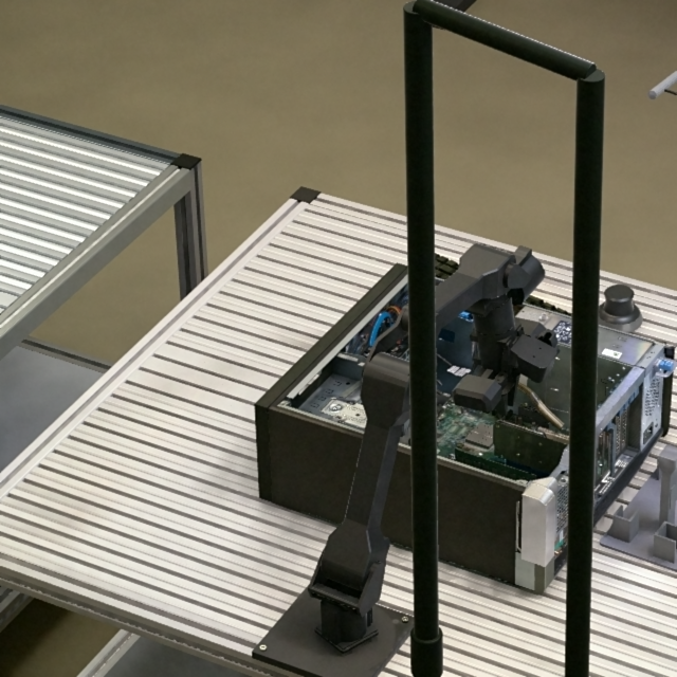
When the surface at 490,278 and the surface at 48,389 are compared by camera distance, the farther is the surface at 48,389.
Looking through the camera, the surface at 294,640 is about 3.7 m away.
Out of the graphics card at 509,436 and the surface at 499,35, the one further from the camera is the graphics card at 509,436.
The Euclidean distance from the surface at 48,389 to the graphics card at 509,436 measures 1.4 m.
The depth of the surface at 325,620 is 3.7 m.
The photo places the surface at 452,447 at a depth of 4.1 m.
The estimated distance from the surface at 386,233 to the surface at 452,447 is 0.6 m.
